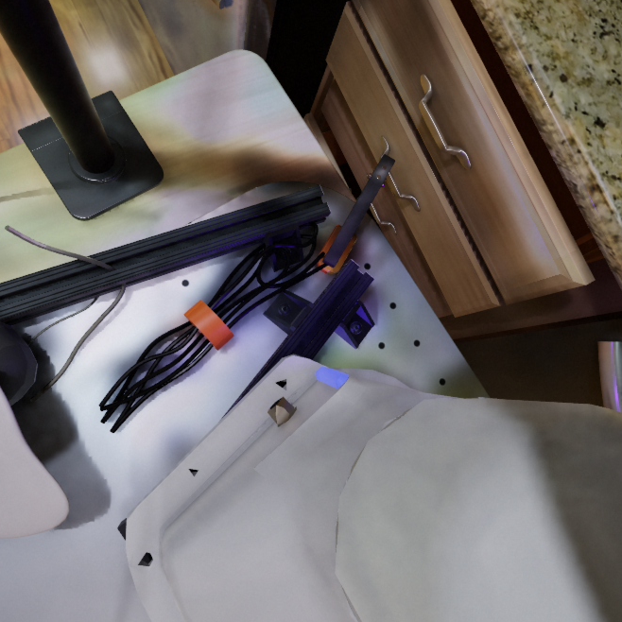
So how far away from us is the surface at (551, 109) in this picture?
17.8 in
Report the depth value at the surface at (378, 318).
15.5 in
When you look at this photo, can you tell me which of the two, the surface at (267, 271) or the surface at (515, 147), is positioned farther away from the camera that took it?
the surface at (515, 147)
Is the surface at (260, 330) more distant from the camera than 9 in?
yes
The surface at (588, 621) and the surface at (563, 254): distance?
18.4 in
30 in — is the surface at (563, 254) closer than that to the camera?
yes
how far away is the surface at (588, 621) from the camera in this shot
3.8 in
